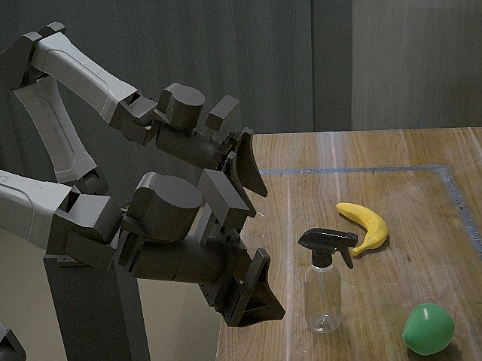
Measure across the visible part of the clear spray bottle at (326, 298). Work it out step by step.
Real size: about 5.8 cm
Edge pixels: (304, 298), (341, 298)
Size in pixels = 341 - 304 = 37 px
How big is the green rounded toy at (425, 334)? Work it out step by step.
Real size: about 7.7 cm
Edge pixels: (415, 351), (443, 308)
Size in pixels = sqrt((443 - 415)^2 + (351 - 308)^2) = 51 px
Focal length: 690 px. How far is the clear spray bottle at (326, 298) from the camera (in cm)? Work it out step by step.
Depth = focal length * real size / size in pixels = 690 * 5.8 / 37 = 108.2 cm
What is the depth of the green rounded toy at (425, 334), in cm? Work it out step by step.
Depth = focal length * real size / size in pixels = 690 * 7.7 / 51 = 104.2 cm
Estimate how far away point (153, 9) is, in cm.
279.3
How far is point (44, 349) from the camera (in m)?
2.422
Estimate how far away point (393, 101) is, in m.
2.996
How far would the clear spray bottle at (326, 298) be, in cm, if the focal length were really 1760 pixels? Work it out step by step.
Depth = focal length * real size / size in pixels = 1760 * 5.8 / 37 = 275.9 cm
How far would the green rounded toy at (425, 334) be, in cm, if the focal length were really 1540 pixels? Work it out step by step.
Depth = focal length * real size / size in pixels = 1540 * 7.7 / 51 = 232.5 cm
